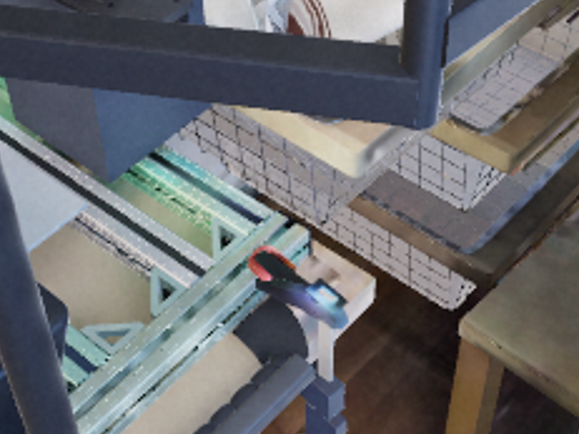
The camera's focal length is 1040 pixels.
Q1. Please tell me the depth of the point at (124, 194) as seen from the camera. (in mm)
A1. 1002 mm

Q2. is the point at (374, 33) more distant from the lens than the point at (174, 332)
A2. yes

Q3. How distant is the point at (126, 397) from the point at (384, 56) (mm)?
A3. 496 mm

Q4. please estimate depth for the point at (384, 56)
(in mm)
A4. 381 mm

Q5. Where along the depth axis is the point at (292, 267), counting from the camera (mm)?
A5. 879 mm

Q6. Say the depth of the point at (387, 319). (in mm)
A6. 1948 mm

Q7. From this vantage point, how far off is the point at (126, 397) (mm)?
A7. 806 mm

